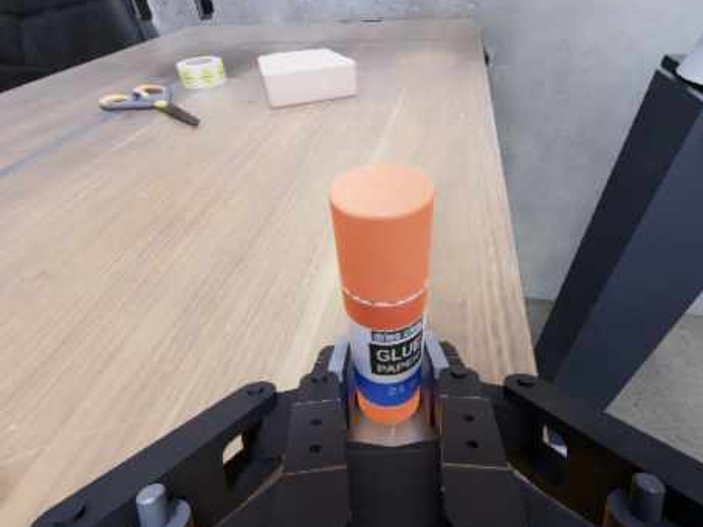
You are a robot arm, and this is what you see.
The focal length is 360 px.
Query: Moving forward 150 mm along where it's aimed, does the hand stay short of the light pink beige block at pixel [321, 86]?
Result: yes
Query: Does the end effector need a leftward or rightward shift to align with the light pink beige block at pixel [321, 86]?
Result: left
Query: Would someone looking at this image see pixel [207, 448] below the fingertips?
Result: yes
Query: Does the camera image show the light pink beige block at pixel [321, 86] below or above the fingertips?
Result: above
